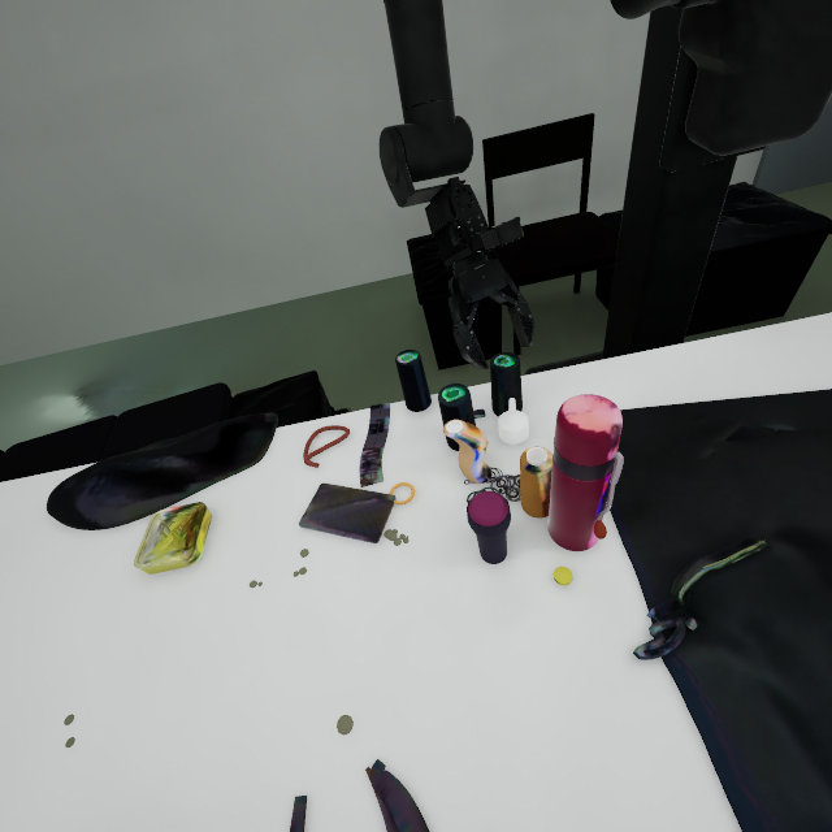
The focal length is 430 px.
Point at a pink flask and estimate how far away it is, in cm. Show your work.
Pixel: (589, 495)
Endpoints: (550, 496), (612, 503)
Apparent size = √((612 − 550)² + (503 − 496)²) = 62 px
True size ≈ 7.1 cm
Distance = focal length × true size ÷ apparent size = 430 × 7.1 ÷ 62 = 49.2 cm
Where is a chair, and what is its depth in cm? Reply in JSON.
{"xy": [529, 259], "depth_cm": 180.6}
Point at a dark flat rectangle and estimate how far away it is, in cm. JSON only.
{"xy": [342, 511], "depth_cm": 68.8}
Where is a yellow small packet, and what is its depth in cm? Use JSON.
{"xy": [165, 544], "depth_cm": 68.4}
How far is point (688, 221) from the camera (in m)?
0.940
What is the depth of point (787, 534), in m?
0.538
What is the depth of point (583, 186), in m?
1.983
